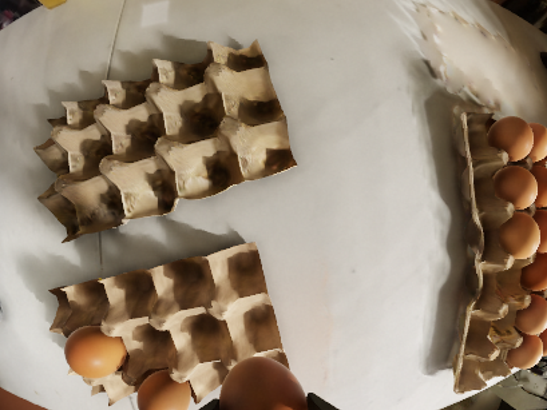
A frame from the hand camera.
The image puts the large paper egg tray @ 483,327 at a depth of 19.2cm.
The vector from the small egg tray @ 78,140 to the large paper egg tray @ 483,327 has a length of 41.7cm.
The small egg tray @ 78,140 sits 18.2cm from the camera.
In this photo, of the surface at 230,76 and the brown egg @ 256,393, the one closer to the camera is the brown egg @ 256,393.
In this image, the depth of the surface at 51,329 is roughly 17.0cm.
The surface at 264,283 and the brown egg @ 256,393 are 9.9cm apart.
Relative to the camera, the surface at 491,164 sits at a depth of 18.9cm.
